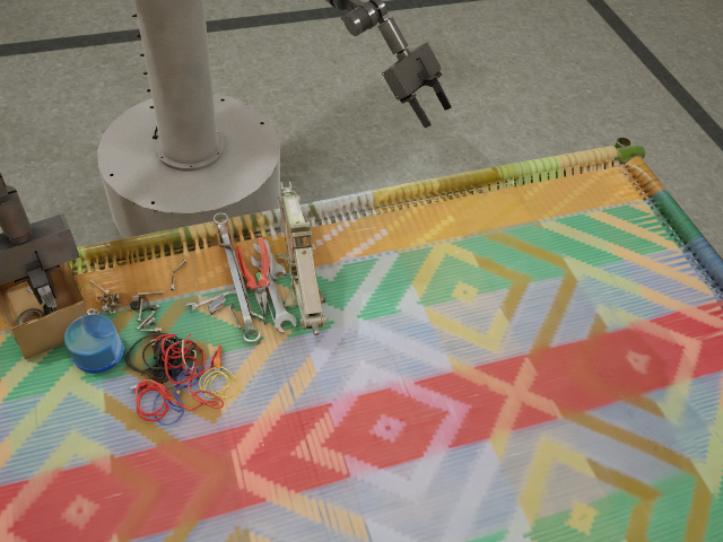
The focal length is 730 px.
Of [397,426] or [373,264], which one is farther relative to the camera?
[373,264]

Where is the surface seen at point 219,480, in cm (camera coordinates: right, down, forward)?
(-25.5, 37.6, 130.8)

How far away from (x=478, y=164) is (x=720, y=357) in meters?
1.181

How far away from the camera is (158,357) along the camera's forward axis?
145.0cm

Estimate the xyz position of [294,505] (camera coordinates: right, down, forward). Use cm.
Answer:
(-11.9, 41.5, 129.1)

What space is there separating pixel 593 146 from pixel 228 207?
141.0cm

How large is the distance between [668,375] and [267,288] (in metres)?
0.867

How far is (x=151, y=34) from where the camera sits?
1.712 metres

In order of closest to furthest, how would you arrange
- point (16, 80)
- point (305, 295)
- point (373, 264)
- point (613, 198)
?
point (305, 295) → point (373, 264) → point (613, 198) → point (16, 80)

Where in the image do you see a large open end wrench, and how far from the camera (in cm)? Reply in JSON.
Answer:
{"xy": [277, 304], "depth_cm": 154.7}

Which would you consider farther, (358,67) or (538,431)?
(358,67)

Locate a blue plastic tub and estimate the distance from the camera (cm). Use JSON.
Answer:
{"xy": [92, 343], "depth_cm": 137.4}

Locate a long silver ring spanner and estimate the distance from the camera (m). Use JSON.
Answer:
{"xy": [237, 283], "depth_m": 1.552}

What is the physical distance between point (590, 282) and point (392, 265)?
454 mm

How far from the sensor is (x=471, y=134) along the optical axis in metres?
2.633

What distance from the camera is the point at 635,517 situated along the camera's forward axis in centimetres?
132.5

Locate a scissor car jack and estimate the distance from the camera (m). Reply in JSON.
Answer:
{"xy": [303, 295], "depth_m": 1.444}

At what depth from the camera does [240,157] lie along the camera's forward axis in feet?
6.806

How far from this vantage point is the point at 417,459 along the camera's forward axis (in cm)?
136.3

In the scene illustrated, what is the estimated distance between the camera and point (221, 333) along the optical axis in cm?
150.2

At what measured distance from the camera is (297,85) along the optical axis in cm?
273.3
